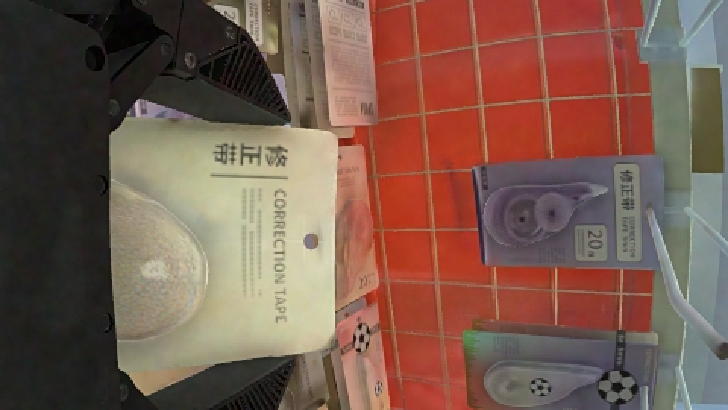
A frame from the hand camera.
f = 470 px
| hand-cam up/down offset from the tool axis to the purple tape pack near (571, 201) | Up by 2.7 centimeters. |
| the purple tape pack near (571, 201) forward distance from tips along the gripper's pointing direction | 16.1 centimeters. |
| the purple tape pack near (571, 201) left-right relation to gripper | Right. |
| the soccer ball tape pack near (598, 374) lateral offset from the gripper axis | Right by 17.2 centimeters. |
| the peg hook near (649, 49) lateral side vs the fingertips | Right. |
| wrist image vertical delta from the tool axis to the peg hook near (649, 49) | Up by 14.4 centimeters. |
